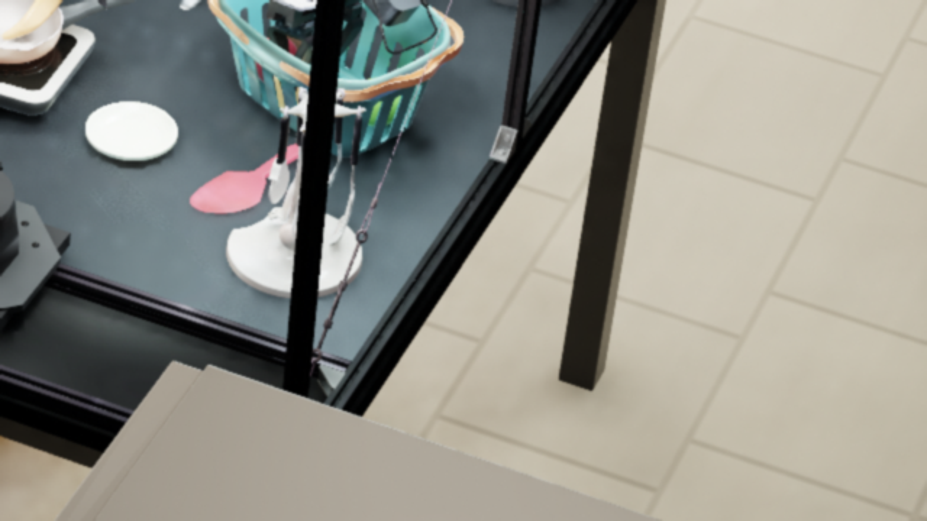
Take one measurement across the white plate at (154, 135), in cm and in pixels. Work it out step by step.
Physical size ≈ 9.8 cm
Edge pixels: (85, 130), (178, 130)
Size in pixels = 178 - 85 = 93 px
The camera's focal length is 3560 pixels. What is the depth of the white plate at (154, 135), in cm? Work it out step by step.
Depth = focal length × physical size / size in pixels = 3560 × 9.8 / 93 = 375.1 cm
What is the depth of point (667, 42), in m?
5.370
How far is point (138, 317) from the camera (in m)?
3.577
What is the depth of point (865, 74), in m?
5.358
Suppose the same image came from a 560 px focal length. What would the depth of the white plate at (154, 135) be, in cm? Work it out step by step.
Depth = focal length × physical size / size in pixels = 560 × 9.8 / 93 = 59.0 cm
